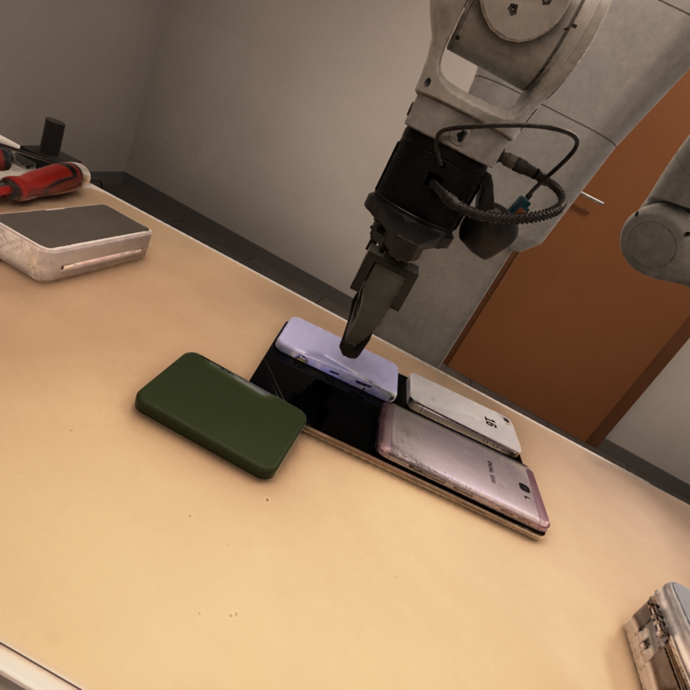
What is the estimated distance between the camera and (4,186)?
44.9 cm

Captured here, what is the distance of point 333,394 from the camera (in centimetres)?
40.8

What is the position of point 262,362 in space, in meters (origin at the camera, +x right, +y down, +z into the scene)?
(-0.065, 0.014, 0.402)

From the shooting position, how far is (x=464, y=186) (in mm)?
368

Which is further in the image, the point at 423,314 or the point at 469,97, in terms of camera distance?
the point at 423,314

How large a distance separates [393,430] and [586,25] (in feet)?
0.96

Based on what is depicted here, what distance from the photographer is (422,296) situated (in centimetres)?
63.5

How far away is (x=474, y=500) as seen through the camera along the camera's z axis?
1.202ft

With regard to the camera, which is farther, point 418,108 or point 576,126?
point 576,126

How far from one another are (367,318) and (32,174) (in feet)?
1.18

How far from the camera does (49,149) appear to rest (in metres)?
0.56

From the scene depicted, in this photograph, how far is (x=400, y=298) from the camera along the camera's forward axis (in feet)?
1.19

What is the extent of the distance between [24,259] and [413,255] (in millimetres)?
281

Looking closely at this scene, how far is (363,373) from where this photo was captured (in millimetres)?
442

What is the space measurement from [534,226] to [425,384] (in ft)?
0.75

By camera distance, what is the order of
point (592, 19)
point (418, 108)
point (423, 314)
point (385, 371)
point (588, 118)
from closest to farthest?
point (592, 19), point (418, 108), point (385, 371), point (588, 118), point (423, 314)

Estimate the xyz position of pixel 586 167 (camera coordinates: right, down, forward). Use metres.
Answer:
(0.252, -0.185, 0.532)
